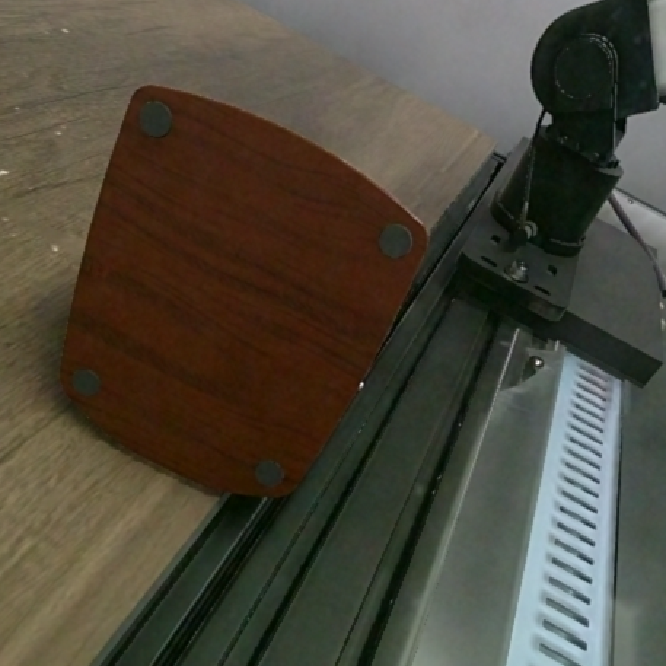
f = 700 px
depth reading for the dark red metronome located at (197, 333): 21.8 centimeters.
farthest of point (261, 75) and point (165, 634): Point (261, 75).
distance between point (537, 251) and the dark red metronome located at (197, 333): 29.1 centimeters.
